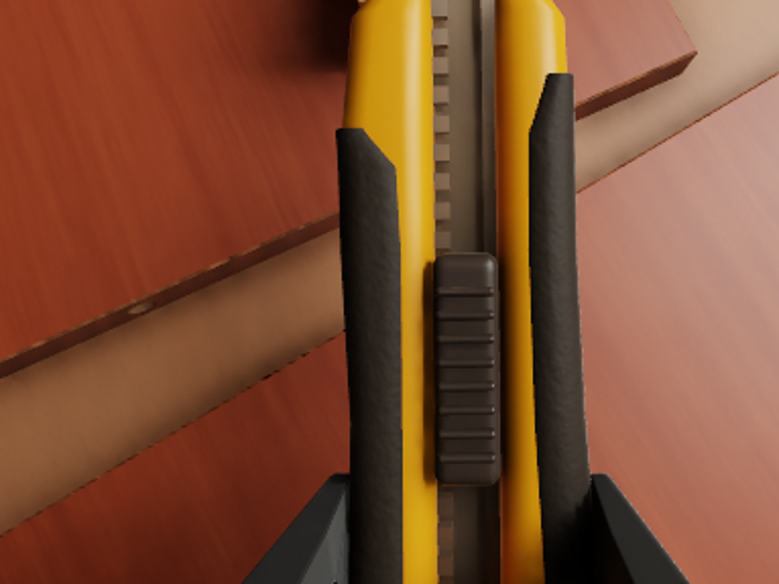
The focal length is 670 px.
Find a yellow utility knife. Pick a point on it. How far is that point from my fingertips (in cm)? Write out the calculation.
Where the fingertips would meet: pixel (470, 500), depth: about 10.7 cm
Yellow utility knife: pixel (436, 428), depth: about 9.7 cm
Ahead = object depth - fingertip depth = 9.7 - 10.7 = -1.0 cm
Right of the fingertips: about -0.5 cm
Down from the fingertips: about -1.5 cm
Straight-line distance = sqrt(ahead^2 + right^2 + down^2) = sqrt((-1.0)^2 + (-0.5)^2 + (-1.5)^2) = 1.9 cm
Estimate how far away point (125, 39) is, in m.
0.20
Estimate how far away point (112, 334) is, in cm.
20.0
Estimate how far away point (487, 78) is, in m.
0.11
